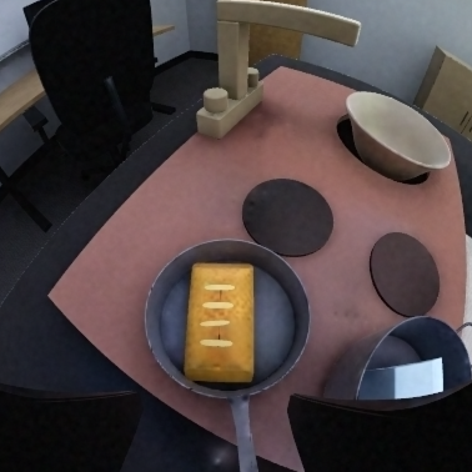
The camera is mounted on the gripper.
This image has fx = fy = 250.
[INFO] the orange brown bread forward distance from tips along the gripper's pointing direction (inches): 3
[INFO] forward reach from the jaw tips to the spot at pixel (279,125) (inches): 12
[INFO] remaining stroke from the jaw tips to the spot at pixel (471,358) (inches): 3
[INFO] TCP correction for the spot at pixel (279,125) (inches; positive means right and up): 3, 7
[INFO] the spot at pixel (344,236) depth along approach from fingertips (inches): 6
[INFO] EE vertical move in image to aim at the spot at pixel (471,358): down
[INFO] the spot at pixel (471,358) L/R of the gripper: right
[INFO] fingertip aim correction toward the spot at pixel (344,236) (inches; positive means right and up): 5, 1
